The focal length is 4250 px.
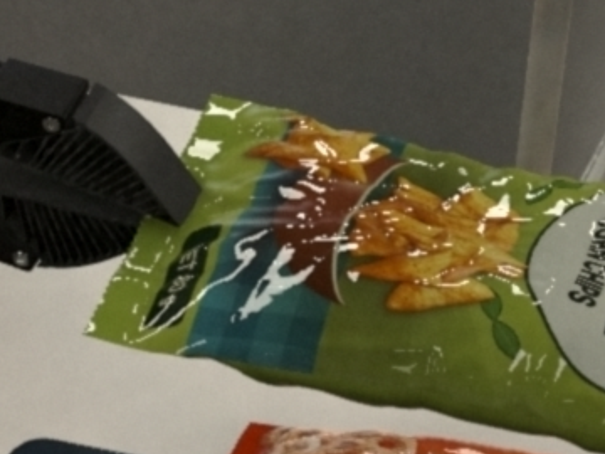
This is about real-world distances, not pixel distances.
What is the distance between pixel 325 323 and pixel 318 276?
0.060 ft

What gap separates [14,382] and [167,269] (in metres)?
0.43

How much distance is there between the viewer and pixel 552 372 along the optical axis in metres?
1.38

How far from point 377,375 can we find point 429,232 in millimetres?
70

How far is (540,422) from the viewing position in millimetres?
1386

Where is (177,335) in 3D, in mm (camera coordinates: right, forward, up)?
(-41, 1395, -36)

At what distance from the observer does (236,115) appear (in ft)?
5.01

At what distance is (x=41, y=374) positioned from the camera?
6.084ft

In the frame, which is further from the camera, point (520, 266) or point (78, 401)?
point (78, 401)

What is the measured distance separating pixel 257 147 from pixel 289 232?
0.253ft

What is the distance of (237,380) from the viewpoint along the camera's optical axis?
1.86m

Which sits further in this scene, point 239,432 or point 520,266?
point 239,432

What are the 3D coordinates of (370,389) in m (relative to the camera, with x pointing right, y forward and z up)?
(0.022, 1.394, -0.053)

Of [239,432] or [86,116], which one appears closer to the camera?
[86,116]

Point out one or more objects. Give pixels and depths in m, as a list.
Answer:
- green snack bag (404, 226): 1.441 m

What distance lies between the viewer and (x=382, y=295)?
1.40 metres

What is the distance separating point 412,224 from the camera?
4.738 feet

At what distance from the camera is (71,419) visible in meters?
1.82
